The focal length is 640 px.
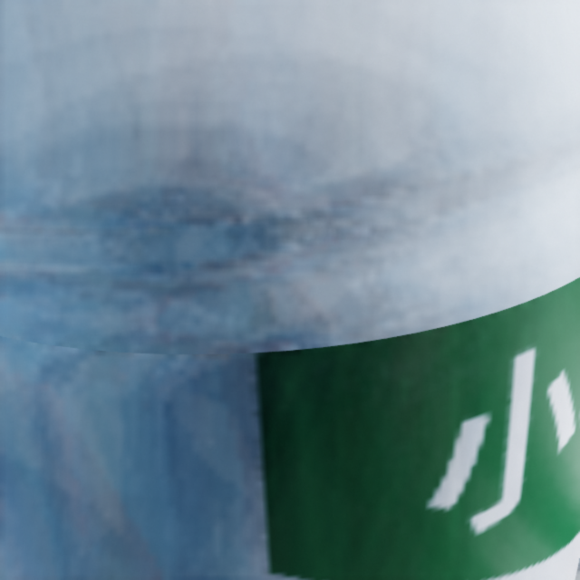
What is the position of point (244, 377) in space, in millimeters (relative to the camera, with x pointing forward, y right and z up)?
(27, -2, -4)

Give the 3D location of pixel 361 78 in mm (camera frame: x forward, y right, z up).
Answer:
(25, 3, 8)

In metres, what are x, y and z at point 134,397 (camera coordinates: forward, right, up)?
(0.027, -0.007, -0.005)

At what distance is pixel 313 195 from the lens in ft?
0.08

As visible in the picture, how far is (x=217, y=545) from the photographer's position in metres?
0.03

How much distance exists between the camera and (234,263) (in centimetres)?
2.6

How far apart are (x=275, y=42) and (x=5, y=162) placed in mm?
12

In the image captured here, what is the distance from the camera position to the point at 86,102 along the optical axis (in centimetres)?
2.5

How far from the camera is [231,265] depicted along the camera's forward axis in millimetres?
26

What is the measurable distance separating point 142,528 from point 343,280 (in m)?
0.01

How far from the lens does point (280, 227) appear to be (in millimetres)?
26

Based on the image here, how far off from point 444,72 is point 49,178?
0.02 metres

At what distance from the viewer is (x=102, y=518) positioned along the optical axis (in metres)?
0.03

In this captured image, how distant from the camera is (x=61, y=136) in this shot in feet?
0.08

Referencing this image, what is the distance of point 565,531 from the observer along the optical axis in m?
0.04
